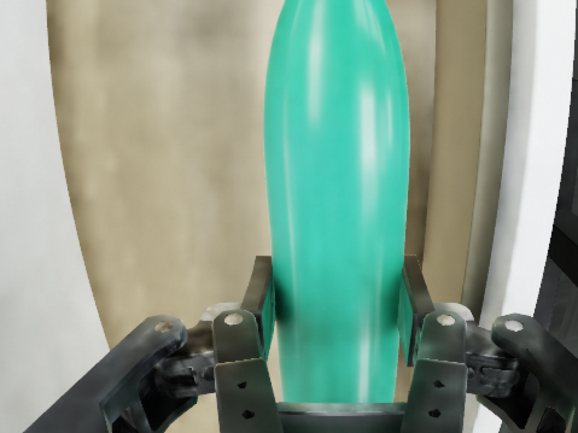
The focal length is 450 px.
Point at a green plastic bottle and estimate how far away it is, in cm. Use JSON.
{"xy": [361, 169], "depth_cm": 12.9}
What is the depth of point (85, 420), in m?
0.078
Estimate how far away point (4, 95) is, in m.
0.117
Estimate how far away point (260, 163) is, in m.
0.270
